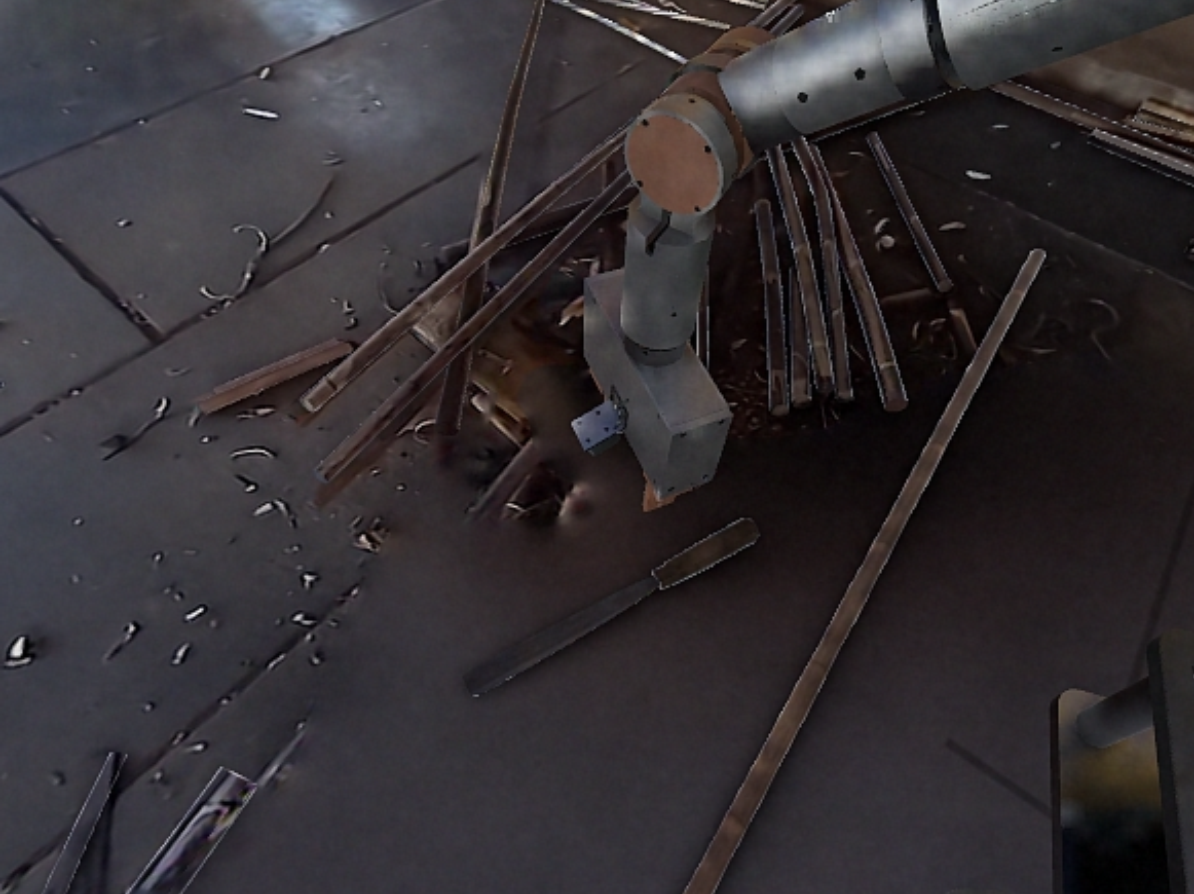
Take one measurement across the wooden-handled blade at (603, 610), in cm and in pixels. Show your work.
Actual span ≈ 32.6 cm
Edges: (466, 687), (755, 526)
Span in the image = √((755 − 466)² + (687 − 526)²) = 331 px
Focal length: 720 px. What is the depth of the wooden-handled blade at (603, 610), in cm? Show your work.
Depth = focal length × actual span / span in the image = 720 × 32.6 / 331 = 70.9 cm
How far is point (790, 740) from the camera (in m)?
0.64
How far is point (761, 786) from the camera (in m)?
0.62
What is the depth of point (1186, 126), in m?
1.20
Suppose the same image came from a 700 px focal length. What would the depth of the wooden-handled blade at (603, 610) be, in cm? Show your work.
Depth = focal length × actual span / span in the image = 700 × 32.6 / 331 = 68.9 cm
